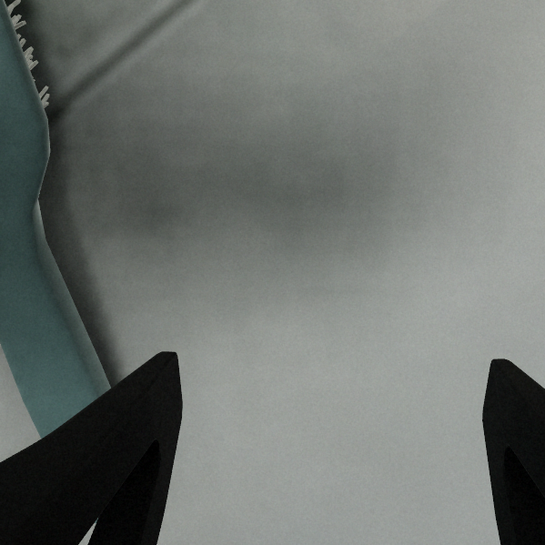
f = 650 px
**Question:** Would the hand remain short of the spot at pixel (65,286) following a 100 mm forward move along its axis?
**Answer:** No.

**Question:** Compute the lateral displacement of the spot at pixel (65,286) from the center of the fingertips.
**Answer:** Something like 7.0 cm to the left.

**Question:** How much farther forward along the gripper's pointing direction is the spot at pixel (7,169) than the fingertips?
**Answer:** Looks like 4.1 cm.

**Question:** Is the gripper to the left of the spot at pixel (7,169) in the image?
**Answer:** No.

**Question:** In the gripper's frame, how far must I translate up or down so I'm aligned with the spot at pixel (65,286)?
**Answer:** Move the gripper 1.3 cm down.

